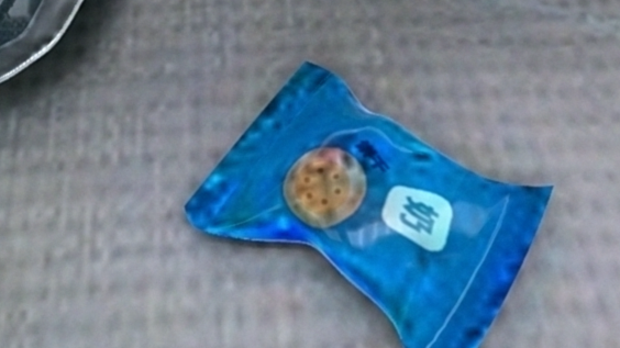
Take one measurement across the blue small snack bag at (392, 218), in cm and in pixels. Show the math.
Physical span ≈ 10.0 cm
Edges: (249, 125), (507, 292)
Span in pixels = √((507 − 249)² + (292 − 125)²) = 307 px
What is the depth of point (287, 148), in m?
0.151
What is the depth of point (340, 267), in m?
0.137
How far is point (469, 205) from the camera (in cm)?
14.4
